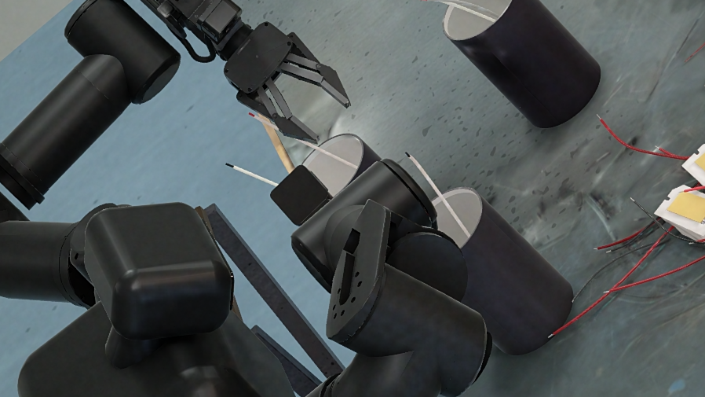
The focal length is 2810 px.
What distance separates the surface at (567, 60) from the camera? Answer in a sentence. The depth of the surface at (567, 60) is 3.18 m.
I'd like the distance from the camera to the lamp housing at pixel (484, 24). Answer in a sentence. The estimated depth of the lamp housing at pixel (484, 24) from the camera is 3.23 m.
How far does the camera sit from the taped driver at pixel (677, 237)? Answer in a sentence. In camera coordinates, the taped driver at pixel (677, 237) has a depth of 2.92 m.
